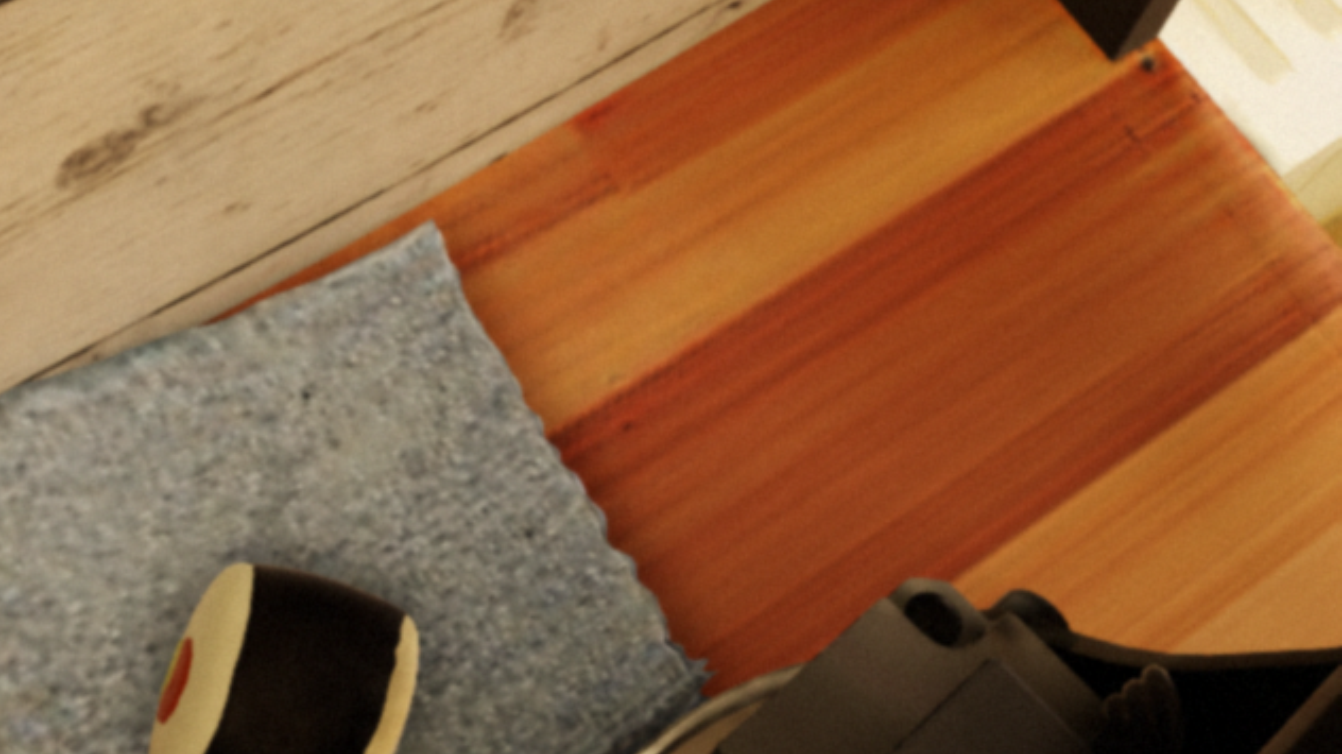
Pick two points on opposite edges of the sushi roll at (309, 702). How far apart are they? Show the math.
Physical size: about 3.5 cm
Edge pixels: (168, 671), (405, 724)
Size in the image = sqrt((405 - 168)^2 + (724 - 671)^2) = 243 px
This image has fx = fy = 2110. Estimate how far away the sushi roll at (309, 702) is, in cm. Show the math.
Depth = focal length * physical size / size in the image = 2110 * 3.5 / 243 = 30.4 cm
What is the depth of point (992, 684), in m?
0.13
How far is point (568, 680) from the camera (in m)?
0.33
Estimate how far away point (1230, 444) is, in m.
0.38
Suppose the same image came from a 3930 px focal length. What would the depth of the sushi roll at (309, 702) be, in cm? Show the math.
Depth = focal length * physical size / size in the image = 3930 * 3.5 / 243 = 56.6 cm
